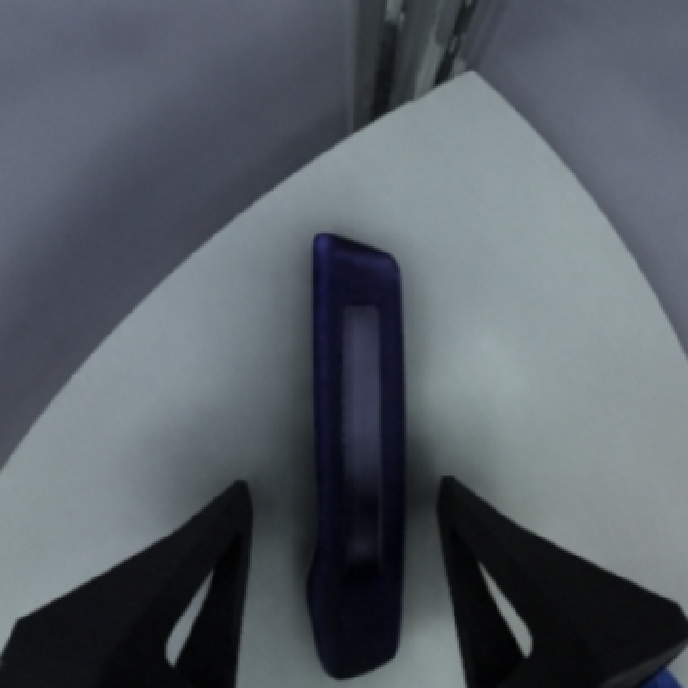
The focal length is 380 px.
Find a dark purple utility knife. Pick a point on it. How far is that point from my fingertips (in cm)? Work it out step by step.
Where the fingertips would meet: at (344, 496), depth ≈ 10.7 cm
Dark purple utility knife: at (351, 300), depth ≈ 10.0 cm
Forward = object depth − fingertip depth = 10.0 − 10.7 = -0.7 cm
Right of the fingertips ≈ 0.2 cm
Down from the fingertips ≈ -5.5 cm
Total distance = √(forward² + right² + down²) = √((-0.7)² + 0.2² + (-5.5)²) = 5.5 cm
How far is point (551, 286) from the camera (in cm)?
11.5
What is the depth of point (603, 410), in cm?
11.6
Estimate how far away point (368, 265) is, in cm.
10.0
